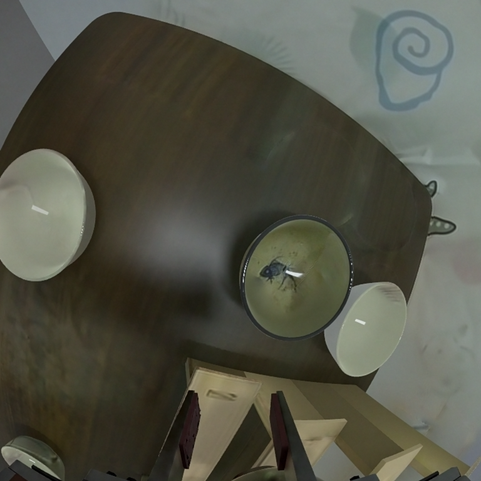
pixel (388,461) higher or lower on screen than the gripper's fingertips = lower
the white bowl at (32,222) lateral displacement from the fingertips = 203 mm to the left
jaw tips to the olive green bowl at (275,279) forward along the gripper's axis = 129 mm
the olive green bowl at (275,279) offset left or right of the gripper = 40 mm to the right
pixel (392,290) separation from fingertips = 222 mm
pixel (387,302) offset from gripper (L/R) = 189 mm to the right
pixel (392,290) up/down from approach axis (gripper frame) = 37 mm up
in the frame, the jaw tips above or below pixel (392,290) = below
